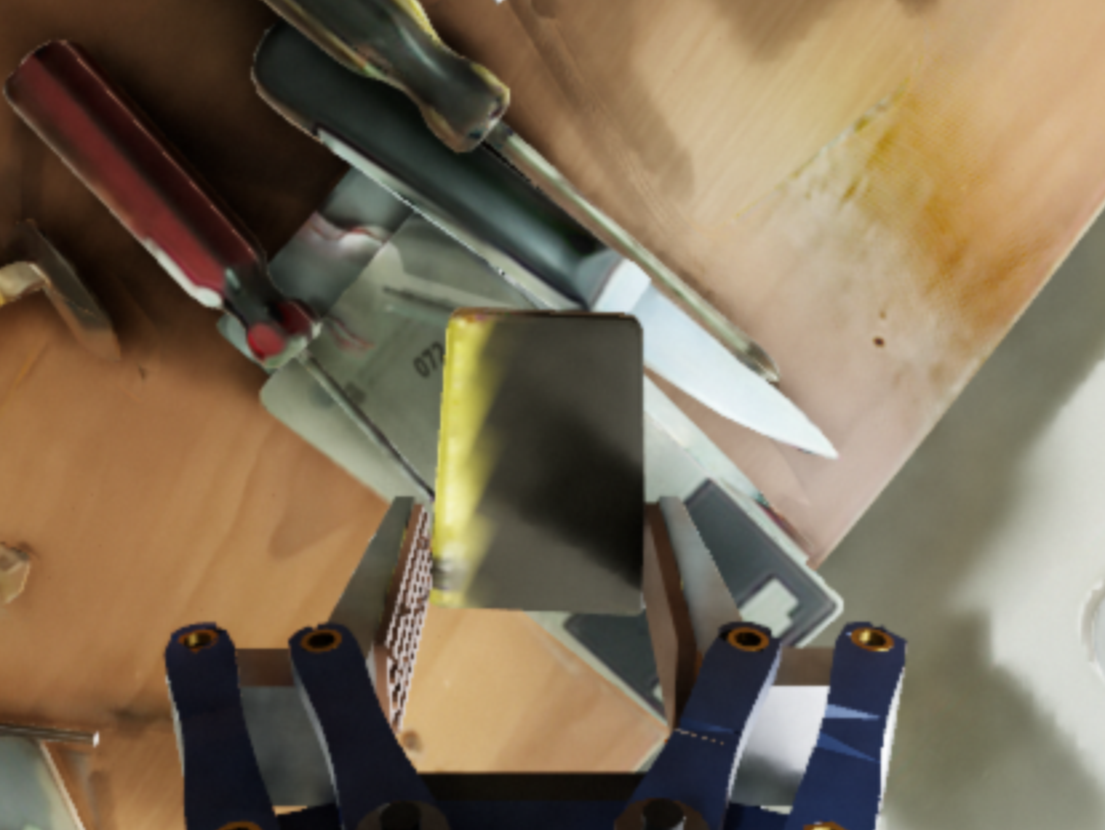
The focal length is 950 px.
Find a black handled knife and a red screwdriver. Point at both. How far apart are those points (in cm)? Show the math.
Black handled knife: pixel (543, 228), depth ~ 21.6 cm
Red screwdriver: pixel (198, 233), depth ~ 21.0 cm
Offset in the image plane ~ 7.6 cm
Depth offset = 21.6 - 21.0 = 0.6 cm
Total distance = sqrt(offset in the image plane**2 + depth offset**2) = sqrt(7.6**2 + 0.6**2) = 7.6 cm
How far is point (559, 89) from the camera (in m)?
0.219
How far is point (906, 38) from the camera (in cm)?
21.5
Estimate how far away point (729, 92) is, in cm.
21.9
